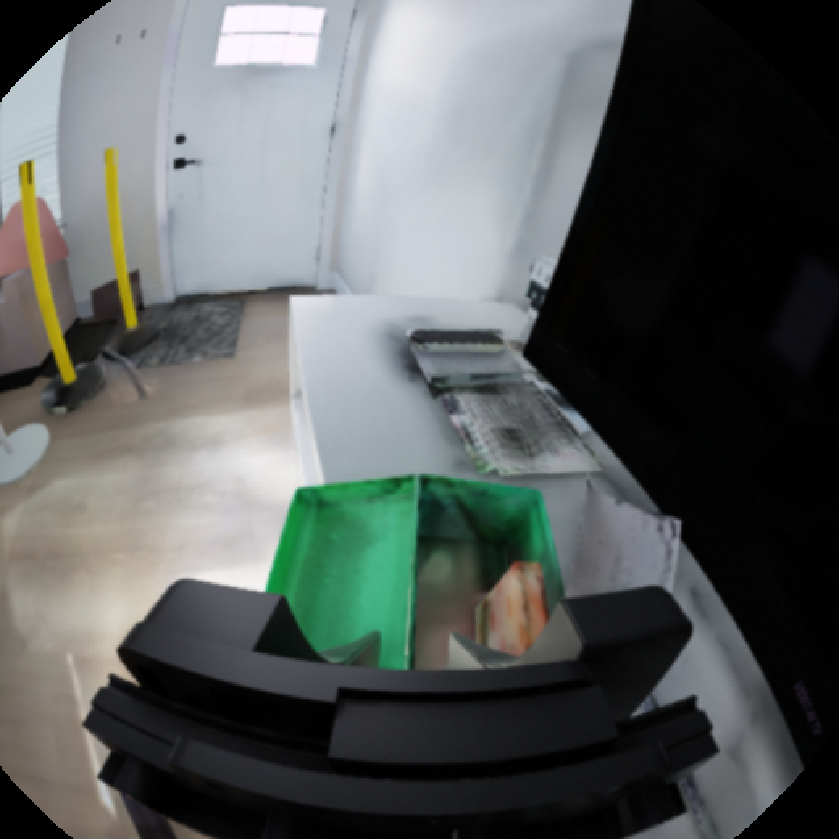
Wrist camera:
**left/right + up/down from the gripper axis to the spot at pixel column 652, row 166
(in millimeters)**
right: 205, up: 285

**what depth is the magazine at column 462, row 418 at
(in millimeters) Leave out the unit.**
361

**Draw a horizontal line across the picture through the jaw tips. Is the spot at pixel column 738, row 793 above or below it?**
below

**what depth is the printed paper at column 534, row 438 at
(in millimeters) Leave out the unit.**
356

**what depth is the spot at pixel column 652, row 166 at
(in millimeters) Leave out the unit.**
198

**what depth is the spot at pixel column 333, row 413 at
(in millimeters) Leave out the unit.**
341

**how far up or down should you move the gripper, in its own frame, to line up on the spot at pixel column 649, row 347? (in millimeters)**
up: 117

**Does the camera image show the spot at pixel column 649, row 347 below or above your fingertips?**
above

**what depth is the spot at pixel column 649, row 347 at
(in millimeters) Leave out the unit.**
251

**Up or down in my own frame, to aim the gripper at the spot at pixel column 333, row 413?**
up

